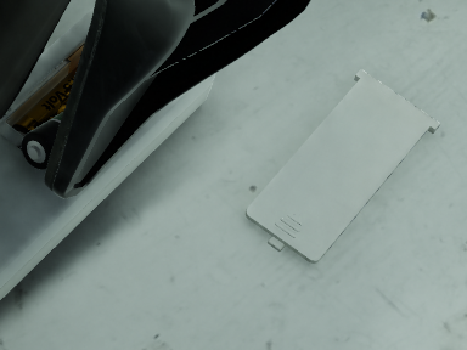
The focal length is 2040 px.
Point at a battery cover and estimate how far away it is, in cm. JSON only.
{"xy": [338, 191], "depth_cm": 54.9}
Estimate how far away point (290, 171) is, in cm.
54.9
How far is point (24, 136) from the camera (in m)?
0.509
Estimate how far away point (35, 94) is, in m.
0.527
